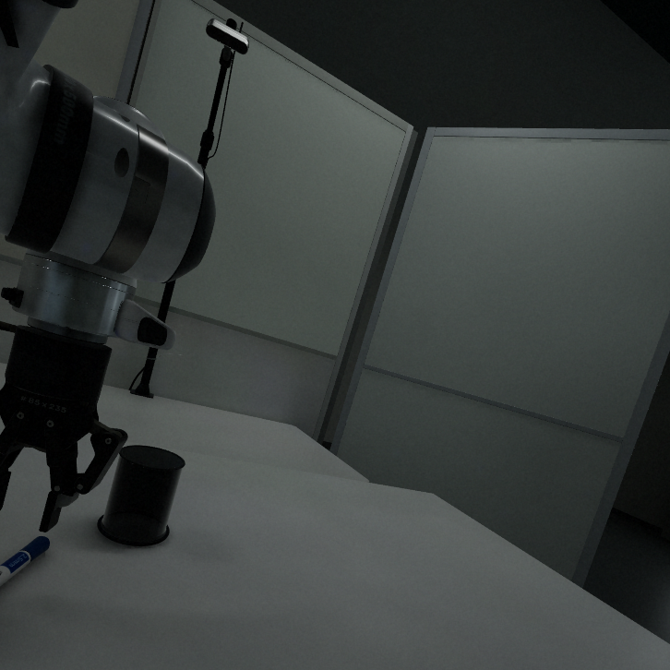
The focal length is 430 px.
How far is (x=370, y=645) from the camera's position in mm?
433

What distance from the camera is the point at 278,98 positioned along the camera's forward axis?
1594 mm

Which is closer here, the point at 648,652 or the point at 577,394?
the point at 648,652

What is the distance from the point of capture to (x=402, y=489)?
114.9cm

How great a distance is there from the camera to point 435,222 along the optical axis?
5.836 ft

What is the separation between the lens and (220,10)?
58.05 inches

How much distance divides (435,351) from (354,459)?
0.54 m

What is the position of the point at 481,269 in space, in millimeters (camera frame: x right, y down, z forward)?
(526, -228, 1684)

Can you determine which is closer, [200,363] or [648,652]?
[648,652]

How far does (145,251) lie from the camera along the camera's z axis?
0.27 m

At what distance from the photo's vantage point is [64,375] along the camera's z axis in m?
0.32

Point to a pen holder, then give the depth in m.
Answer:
(149,509), 0.480 m

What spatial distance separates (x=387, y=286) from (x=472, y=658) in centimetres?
144.2

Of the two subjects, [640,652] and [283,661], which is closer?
[283,661]

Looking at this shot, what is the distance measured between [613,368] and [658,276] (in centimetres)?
31.0

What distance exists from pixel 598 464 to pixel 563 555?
0.32 metres

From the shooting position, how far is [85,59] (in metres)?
1.29

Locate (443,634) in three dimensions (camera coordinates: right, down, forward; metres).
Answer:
(0.133, 0.369, 0.502)
